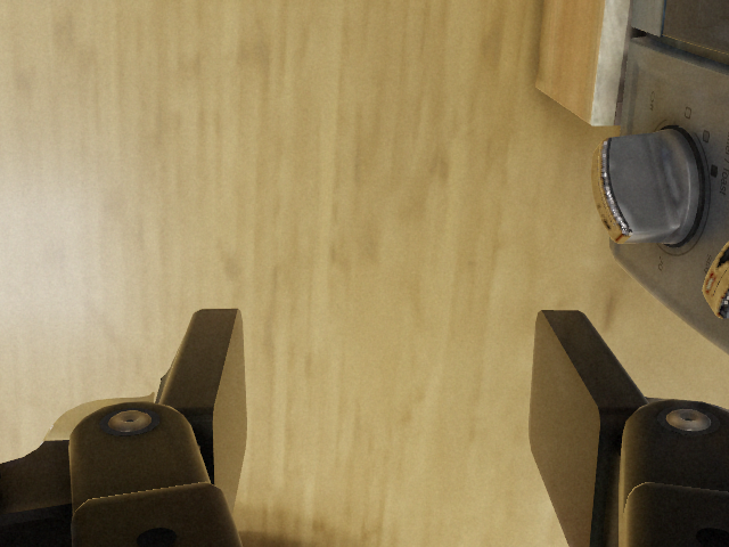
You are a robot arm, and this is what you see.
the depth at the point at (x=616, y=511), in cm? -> Roughly 10.7 centimetres.
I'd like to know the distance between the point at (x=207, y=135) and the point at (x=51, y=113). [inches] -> 2.4 inches or so.
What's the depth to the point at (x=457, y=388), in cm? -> Around 45.2 centimetres.
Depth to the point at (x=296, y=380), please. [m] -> 0.440 metres.
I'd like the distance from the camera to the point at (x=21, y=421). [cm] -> Roughly 42.9 centimetres.
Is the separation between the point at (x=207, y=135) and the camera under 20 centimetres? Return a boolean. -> False
